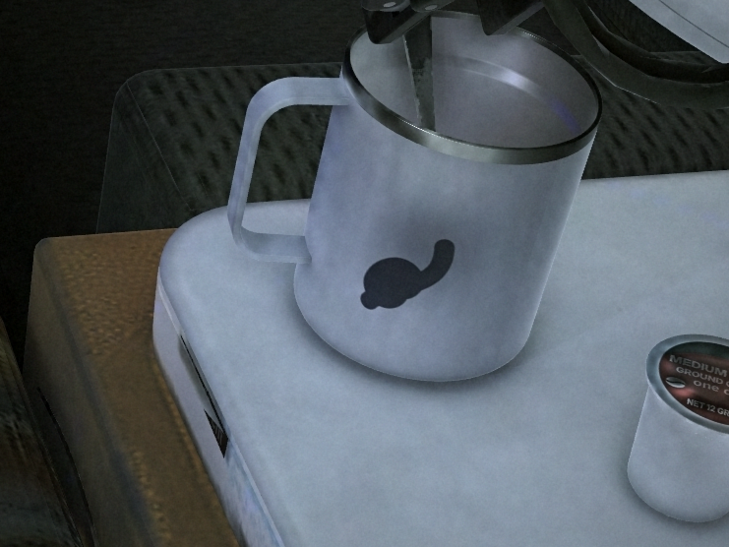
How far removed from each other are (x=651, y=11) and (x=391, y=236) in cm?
18.8

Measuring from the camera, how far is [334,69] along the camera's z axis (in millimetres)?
880

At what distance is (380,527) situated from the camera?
54.9 centimetres

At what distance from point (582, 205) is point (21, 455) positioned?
0.810 ft

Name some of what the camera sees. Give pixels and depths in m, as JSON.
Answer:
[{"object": "white mug", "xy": [478, 237], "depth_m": 0.571}]

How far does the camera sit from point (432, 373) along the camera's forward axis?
60.4 centimetres

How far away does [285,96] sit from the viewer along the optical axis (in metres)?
0.57

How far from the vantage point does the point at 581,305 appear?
2.181 feet

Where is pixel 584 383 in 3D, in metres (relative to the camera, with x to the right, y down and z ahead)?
(0.078, 0.039, 0.627)

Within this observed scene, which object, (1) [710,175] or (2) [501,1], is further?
(1) [710,175]

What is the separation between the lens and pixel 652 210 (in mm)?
728

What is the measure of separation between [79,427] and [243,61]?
61.1cm

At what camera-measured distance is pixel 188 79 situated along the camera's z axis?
33.46 inches

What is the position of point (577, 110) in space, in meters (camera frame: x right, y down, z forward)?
(0.073, -0.056, 0.608)

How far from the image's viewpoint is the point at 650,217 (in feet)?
2.37

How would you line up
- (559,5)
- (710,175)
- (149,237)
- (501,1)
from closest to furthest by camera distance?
1. (559,5)
2. (501,1)
3. (149,237)
4. (710,175)

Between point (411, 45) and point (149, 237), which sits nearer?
point (411, 45)

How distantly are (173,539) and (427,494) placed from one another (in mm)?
85
